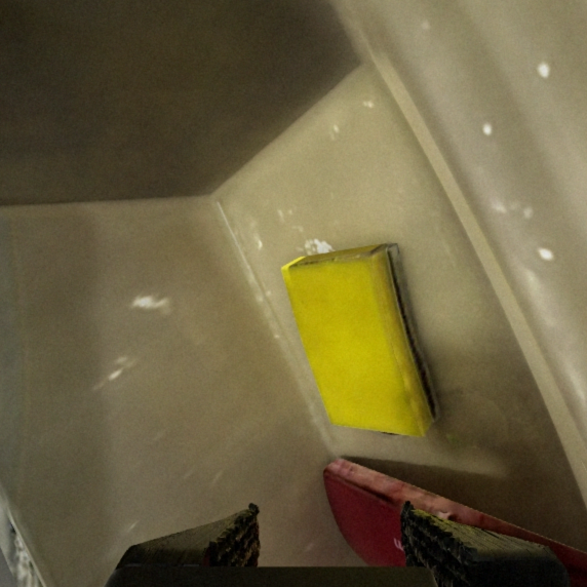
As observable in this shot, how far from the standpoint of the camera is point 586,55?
0.102m

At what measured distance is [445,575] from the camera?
133mm

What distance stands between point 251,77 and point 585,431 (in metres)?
0.201

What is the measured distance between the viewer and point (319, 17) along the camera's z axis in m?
0.209

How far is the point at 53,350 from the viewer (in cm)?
28.6

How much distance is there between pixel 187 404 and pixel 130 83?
20.0cm

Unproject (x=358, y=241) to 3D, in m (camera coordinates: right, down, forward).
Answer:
(0.041, -0.033, 0.314)

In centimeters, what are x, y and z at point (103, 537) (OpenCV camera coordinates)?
(-10.1, 13.0, 28.1)

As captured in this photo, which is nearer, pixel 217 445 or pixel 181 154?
pixel 181 154

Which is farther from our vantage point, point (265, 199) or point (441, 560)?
point (265, 199)

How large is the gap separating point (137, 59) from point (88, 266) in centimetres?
15.0

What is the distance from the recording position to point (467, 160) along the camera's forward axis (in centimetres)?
13.9

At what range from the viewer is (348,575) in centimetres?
10.8

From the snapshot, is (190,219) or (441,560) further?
(190,219)

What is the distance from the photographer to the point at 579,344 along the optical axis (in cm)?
13.1

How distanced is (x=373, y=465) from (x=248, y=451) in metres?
0.096

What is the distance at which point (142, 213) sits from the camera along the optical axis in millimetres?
340
